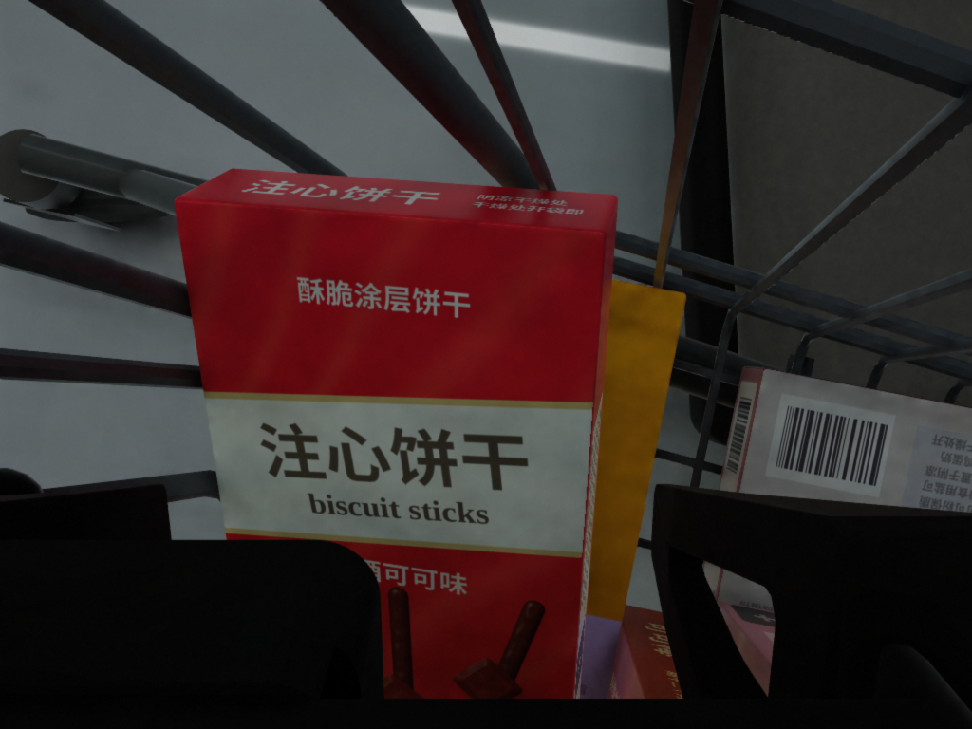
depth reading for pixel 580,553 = 179 mm
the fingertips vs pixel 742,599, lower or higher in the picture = Higher
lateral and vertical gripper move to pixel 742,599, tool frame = Right by 86 mm / down by 59 mm
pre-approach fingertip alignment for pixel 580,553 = Right by 33 mm / down by 13 mm
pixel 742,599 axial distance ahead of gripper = 70 mm
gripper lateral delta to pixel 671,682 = Right by 58 mm
